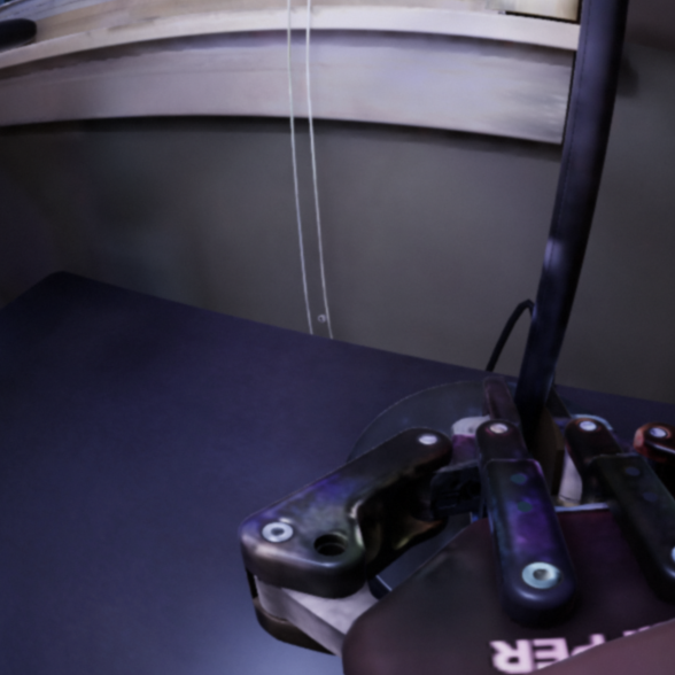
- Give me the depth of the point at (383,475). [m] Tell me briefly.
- Measured from the camera, the point at (383,475) is 0.103 meters away.
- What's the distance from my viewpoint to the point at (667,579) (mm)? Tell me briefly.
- The distance between the lens and the point at (667,579) is 58 millimeters.
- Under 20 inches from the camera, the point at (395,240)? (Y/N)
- Y
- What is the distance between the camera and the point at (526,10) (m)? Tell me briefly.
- The distance between the lens and the point at (526,10) is 0.222 meters.
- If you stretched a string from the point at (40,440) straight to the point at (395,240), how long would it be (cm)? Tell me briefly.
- Straight-line distance, the point at (40,440) to the point at (395,240): 27.9 centimeters.
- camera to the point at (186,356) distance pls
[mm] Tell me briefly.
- Looking through the camera, the point at (186,356) is about 282 millimeters away.
